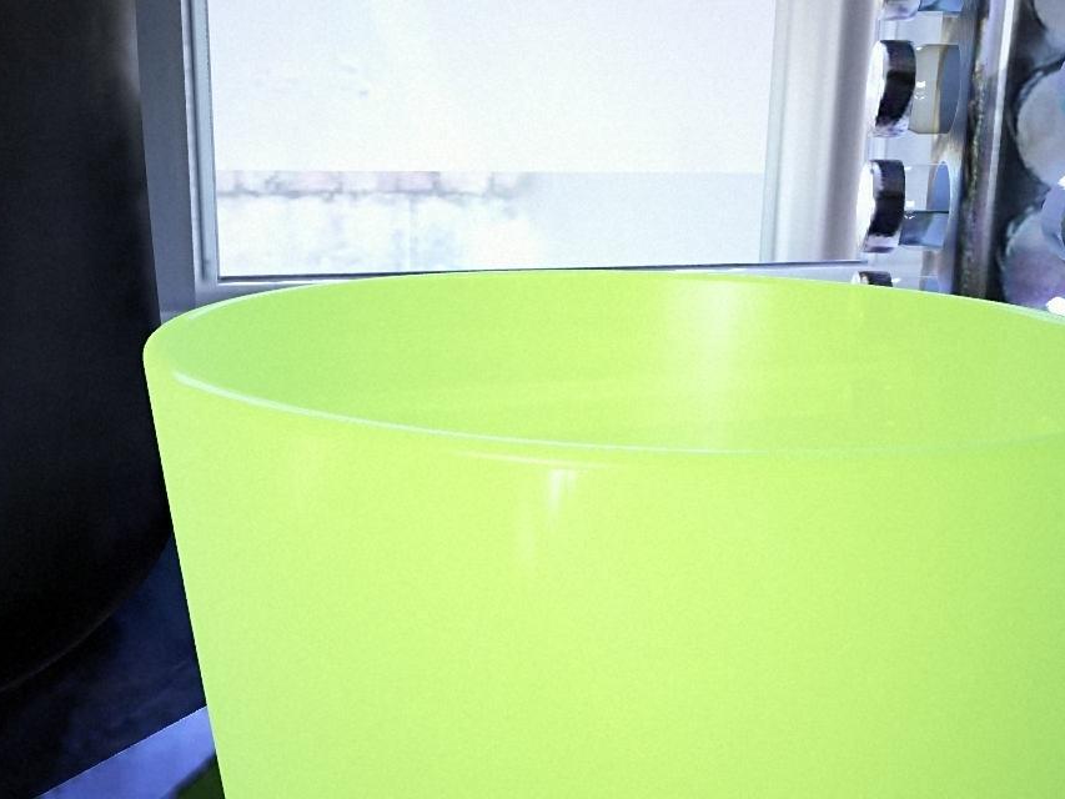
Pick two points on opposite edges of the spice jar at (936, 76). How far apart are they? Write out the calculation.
Actual size ≈ 4.2 cm
Edge pixels: (931, 134), (940, 43)
Size in pixels = √((940 - 931)² + (134 - 43)²) = 91 px
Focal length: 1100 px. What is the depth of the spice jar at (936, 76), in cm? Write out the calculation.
Distance = focal length × actual size / size in pixels = 1100 × 4.2 / 91 = 50.8 cm
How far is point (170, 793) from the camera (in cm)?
8.1
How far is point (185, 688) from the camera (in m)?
0.417
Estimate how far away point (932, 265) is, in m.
0.561
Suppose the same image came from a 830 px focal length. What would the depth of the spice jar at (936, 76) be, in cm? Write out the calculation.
Distance = focal length × actual size / size in pixels = 830 × 4.2 / 91 = 38.3 cm
